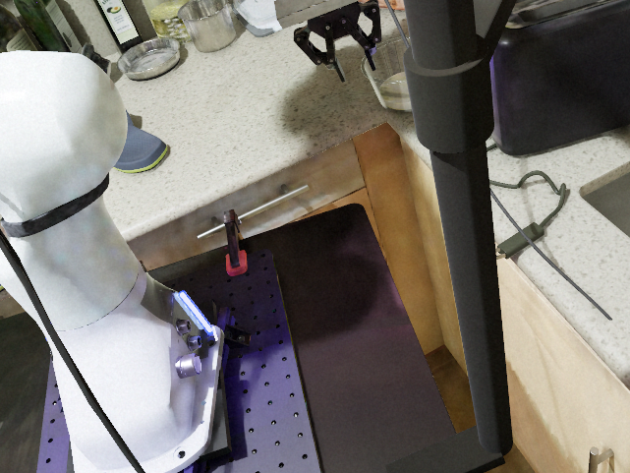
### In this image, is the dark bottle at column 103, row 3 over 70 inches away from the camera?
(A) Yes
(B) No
B

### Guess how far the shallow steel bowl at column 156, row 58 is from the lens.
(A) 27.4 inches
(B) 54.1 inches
B

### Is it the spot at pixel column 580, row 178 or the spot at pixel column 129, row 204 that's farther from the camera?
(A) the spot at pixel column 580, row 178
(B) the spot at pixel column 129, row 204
B

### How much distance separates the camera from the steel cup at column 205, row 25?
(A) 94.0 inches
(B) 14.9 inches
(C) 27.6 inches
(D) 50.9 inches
D

